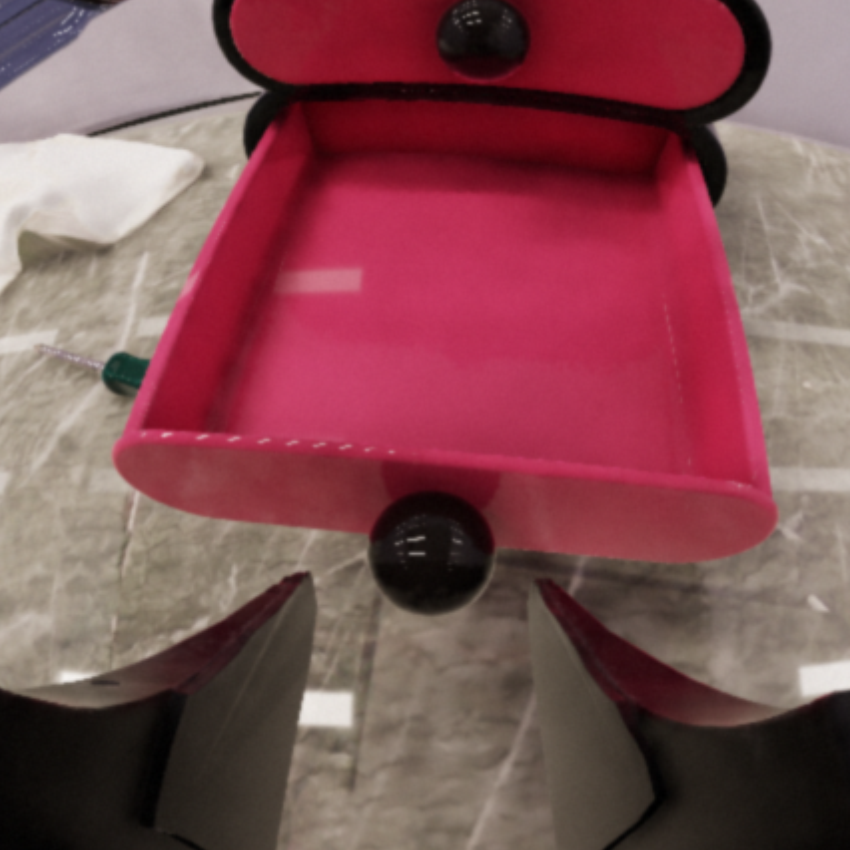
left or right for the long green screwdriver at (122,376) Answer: left
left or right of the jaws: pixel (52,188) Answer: left
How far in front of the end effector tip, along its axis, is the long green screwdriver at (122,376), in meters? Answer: 0.138 meters
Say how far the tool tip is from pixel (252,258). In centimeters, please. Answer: 14.2 centimeters
